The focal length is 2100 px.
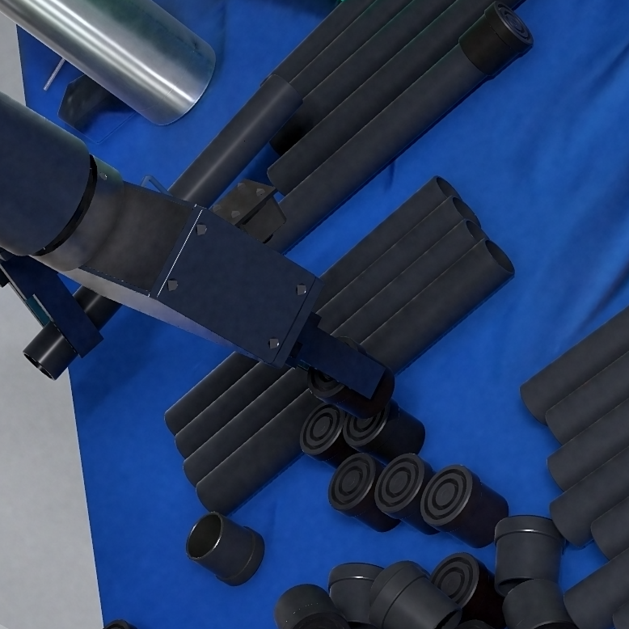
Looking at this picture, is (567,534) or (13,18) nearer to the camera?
(567,534)

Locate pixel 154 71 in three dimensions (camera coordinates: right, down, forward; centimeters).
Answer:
(-10.9, -16.5, 142.9)

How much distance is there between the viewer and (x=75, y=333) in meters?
1.173

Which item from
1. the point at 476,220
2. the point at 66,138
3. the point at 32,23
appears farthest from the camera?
the point at 32,23

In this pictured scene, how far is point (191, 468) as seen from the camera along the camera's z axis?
1.184 meters

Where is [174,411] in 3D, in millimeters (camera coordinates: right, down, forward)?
(-82, 56, 1226)

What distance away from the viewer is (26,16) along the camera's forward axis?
139.0 cm

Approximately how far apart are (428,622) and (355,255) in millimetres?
296

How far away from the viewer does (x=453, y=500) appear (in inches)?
39.32

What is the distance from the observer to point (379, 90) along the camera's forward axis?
1.246 metres

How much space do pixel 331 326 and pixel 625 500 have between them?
0.280 metres

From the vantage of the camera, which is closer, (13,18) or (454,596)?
(454,596)

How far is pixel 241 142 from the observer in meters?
1.212

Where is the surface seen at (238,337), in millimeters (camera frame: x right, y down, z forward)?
(-32, 10, 877)

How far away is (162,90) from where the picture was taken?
1439 mm

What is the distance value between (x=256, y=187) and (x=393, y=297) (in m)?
0.187

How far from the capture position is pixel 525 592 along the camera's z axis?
93.3cm

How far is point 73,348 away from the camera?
1178 millimetres

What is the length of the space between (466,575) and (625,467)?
0.091 m

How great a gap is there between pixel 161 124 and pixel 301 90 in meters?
0.185

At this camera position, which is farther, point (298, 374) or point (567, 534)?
point (298, 374)

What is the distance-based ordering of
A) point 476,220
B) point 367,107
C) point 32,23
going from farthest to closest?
point 32,23
point 367,107
point 476,220

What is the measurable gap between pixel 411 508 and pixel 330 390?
7.4 cm
